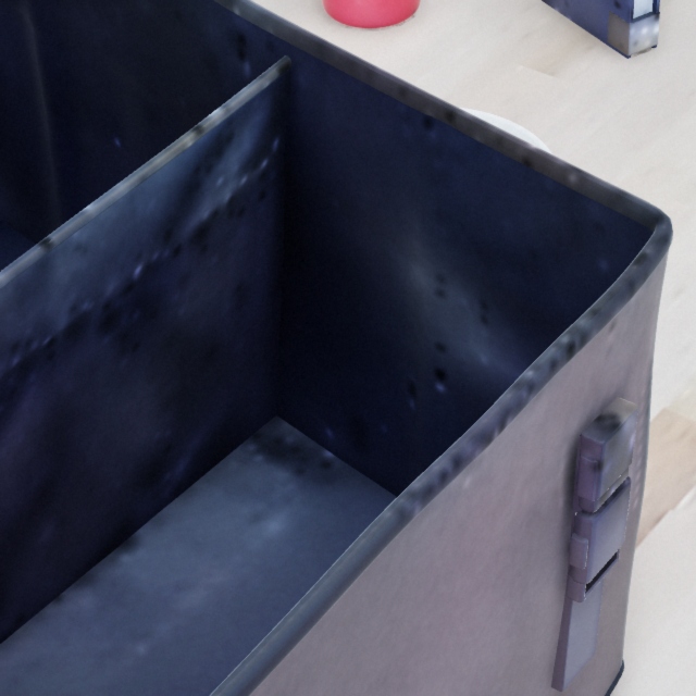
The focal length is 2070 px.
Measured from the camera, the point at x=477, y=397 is 724 mm away.
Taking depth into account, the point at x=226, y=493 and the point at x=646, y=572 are 163 mm apart.
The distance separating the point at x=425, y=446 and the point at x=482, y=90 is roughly 331 mm.
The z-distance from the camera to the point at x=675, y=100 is 1028 mm.
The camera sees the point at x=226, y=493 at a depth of 797 mm.
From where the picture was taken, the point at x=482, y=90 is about 1040 mm away.
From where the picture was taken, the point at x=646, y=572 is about 781 mm away.
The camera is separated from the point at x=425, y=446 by 756 mm.
